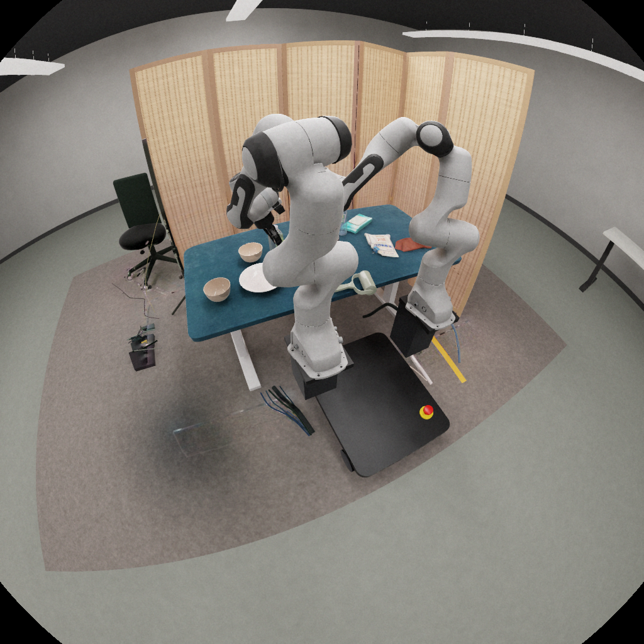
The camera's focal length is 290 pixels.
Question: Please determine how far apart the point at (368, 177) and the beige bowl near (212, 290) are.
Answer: Approximately 781mm

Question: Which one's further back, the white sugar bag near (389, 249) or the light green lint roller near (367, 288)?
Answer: The white sugar bag

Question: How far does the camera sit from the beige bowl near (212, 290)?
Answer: Approximately 1168mm

